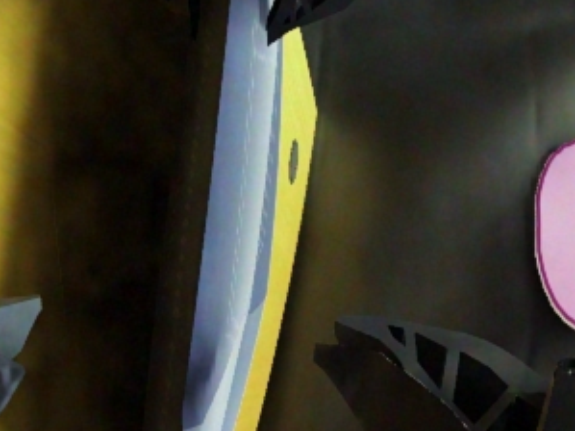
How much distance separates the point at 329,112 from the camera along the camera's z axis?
0.77m

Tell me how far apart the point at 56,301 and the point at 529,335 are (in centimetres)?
58.3

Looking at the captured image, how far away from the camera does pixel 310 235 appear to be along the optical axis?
71.0cm

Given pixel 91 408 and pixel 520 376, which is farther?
pixel 91 408

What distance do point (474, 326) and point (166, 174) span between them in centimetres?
49.6

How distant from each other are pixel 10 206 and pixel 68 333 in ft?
0.21

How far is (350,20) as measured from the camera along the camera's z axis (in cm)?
77.7

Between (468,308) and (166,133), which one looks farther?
(468,308)

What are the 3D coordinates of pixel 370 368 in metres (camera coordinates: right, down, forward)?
(0.018, 0.032, 0.093)

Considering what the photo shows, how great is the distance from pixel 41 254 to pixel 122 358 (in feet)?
0.29

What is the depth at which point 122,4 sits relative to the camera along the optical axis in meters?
0.17

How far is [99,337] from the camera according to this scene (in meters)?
0.19

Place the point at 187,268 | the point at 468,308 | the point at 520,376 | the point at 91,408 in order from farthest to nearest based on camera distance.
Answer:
1. the point at 468,308
2. the point at 91,408
3. the point at 187,268
4. the point at 520,376

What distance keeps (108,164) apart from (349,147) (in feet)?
1.98

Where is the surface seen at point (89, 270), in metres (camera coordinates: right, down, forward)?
(-0.078, 0.024, 0.175)

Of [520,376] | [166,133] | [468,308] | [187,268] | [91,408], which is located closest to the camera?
[520,376]

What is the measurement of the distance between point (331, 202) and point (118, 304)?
54.3 centimetres

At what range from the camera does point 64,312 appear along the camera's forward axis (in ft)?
0.53

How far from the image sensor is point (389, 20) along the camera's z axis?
0.76 metres

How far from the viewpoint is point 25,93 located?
0.12 m

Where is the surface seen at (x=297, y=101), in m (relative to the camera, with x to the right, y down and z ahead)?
(0.014, -0.144, 0.579)

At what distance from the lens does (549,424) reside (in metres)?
0.05

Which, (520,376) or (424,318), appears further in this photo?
(424,318)
